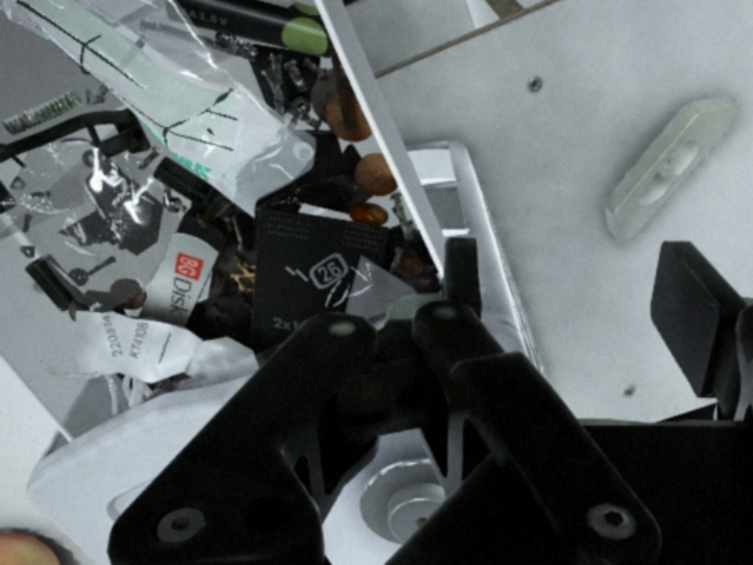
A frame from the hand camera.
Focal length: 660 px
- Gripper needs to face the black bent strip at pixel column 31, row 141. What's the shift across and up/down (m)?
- left by 0.168 m / up by 0.016 m
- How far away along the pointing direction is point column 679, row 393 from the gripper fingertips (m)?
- 0.224 m
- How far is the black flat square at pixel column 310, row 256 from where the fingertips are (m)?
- 0.105 m
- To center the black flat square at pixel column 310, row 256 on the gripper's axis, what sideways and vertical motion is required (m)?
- left by 0.078 m / down by 0.025 m
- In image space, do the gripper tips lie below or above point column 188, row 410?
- above
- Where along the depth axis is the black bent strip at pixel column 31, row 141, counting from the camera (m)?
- 0.220 m
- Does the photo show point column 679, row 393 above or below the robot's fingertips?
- below
